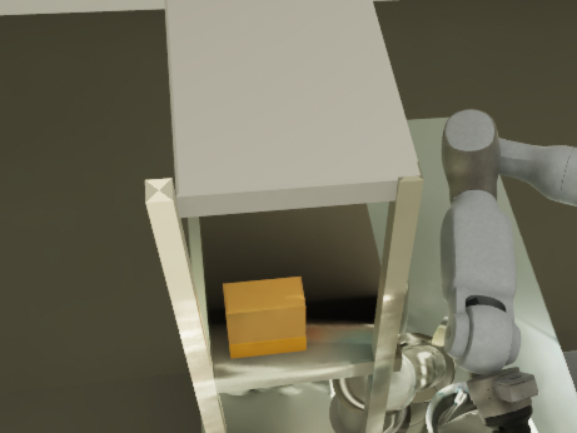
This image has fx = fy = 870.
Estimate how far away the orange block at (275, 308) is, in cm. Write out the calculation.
True size ≈ 8.9 cm
Opposite edges: (225, 314), (305, 306)
Size in pixels = sqrt((305 - 225)^2 + (314 - 306)^2) = 80 px
Distance = focal length * true size / size in pixels = 870 * 8.9 / 80 = 96.8 cm
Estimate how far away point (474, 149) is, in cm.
132.6
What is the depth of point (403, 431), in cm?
130.9
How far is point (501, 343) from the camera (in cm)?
115.5
